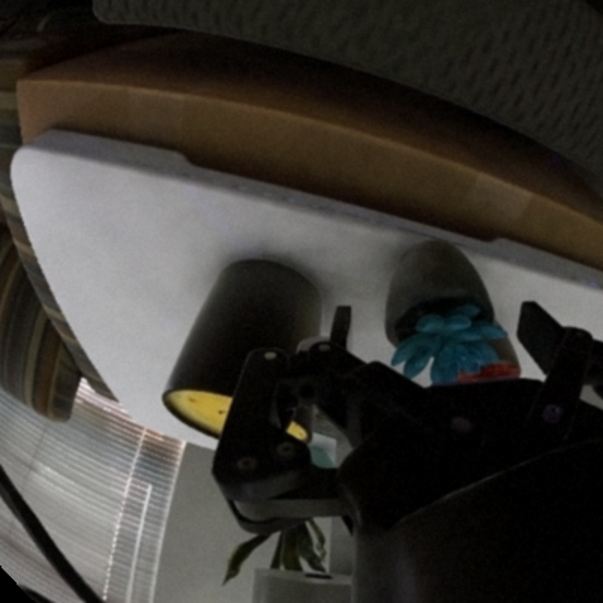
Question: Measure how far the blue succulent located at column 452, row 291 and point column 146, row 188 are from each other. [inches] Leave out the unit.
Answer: 7.6

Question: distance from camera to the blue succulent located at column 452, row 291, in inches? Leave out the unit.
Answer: 5.9

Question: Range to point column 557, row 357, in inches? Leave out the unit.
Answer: 3.2

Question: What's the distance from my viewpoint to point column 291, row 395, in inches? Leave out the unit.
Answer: 4.5

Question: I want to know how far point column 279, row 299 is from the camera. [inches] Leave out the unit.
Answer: 7.8

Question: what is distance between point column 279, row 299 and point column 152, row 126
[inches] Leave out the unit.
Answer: 6.1

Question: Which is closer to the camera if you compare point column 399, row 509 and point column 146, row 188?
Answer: point column 399, row 509

